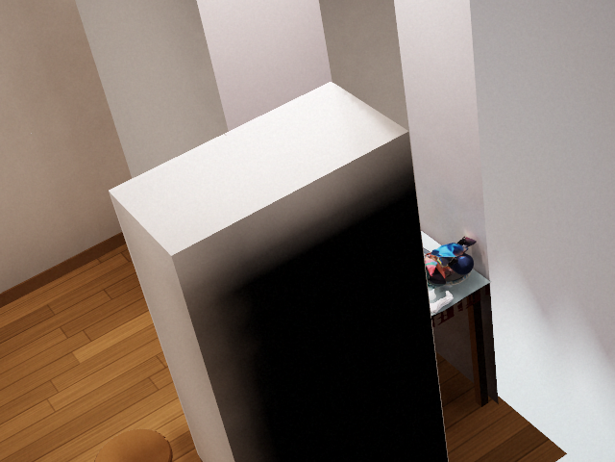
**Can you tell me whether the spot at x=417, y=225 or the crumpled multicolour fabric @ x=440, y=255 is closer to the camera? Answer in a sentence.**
Between the crumpled multicolour fabric @ x=440, y=255 and the spot at x=417, y=225, the nearer to the camera turns out to be the spot at x=417, y=225.

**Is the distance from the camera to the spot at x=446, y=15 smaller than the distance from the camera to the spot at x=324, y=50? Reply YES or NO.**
YES

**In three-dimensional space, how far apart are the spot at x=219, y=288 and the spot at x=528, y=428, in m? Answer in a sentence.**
Measured in 3D, the distance from the spot at x=219, y=288 to the spot at x=528, y=428 is 2.18 m.

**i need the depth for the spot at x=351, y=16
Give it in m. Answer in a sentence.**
From the lens, the spot at x=351, y=16 is about 3.14 m away.

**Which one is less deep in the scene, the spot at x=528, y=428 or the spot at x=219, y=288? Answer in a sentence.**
Of the spot at x=528, y=428 and the spot at x=219, y=288, the lower depth value goes to the spot at x=219, y=288.

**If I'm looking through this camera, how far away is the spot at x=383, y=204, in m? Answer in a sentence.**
The camera is separated from the spot at x=383, y=204 by 3.25 m.

